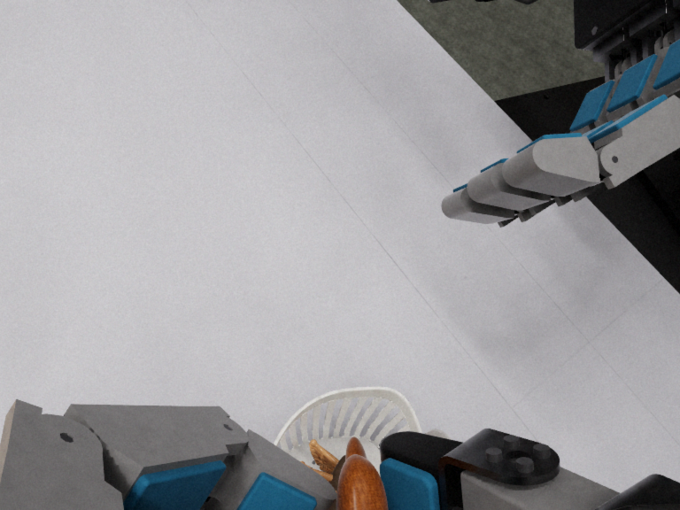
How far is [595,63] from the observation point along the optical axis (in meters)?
1.55

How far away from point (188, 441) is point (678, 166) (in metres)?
0.95

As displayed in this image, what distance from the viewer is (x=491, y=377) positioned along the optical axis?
430mm

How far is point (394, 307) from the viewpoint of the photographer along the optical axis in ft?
1.44

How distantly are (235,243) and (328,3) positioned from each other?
11.31 inches

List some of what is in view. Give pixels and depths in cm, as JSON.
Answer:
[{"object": "white slatted plastic basket", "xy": [340, 444], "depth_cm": 38.1}]

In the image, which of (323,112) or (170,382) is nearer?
(170,382)

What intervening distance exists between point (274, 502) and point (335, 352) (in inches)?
10.26

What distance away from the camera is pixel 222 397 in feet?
1.26

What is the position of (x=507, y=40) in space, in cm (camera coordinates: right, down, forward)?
(43.9, -56.3, 152.8)

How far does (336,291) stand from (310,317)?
30 millimetres

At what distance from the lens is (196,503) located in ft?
0.46

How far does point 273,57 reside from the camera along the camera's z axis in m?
0.53

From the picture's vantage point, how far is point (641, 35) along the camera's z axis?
327 mm

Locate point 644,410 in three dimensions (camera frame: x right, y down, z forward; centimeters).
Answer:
(22.9, 11.7, 44.3)

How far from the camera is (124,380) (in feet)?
1.23

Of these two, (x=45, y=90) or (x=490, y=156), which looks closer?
(x=45, y=90)

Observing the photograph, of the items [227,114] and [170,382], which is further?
[227,114]
